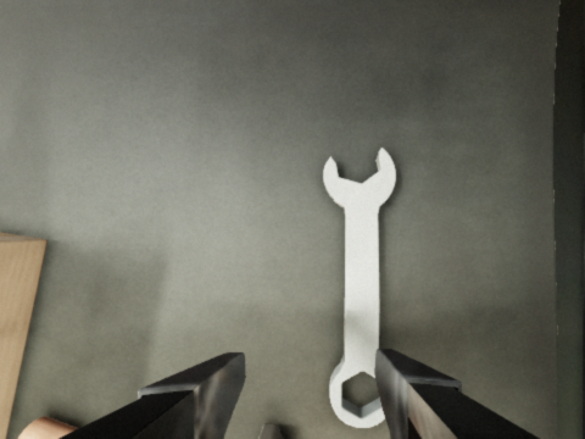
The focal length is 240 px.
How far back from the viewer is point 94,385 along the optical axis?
169mm

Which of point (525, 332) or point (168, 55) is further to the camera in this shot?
point (168, 55)

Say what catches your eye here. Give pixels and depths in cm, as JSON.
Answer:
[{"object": "grey wrench", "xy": [361, 272], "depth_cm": 13.3}]

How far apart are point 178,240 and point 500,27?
0.248 metres

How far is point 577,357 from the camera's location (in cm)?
11.8

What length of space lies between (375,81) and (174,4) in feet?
0.460

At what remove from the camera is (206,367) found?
70 millimetres

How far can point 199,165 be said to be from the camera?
16.2 centimetres

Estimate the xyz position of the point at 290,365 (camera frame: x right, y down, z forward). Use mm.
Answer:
(2, 90, 148)

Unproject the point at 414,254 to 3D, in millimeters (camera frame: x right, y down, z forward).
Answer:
(79, 22, 136)

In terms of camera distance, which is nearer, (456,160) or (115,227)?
(456,160)

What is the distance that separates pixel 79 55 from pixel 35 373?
202mm

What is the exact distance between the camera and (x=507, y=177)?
12.8 centimetres

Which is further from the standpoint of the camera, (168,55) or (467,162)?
(168,55)

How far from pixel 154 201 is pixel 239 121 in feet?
0.244

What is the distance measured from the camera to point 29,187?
0.181 metres

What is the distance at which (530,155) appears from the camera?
0.125 meters

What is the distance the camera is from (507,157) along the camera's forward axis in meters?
0.128
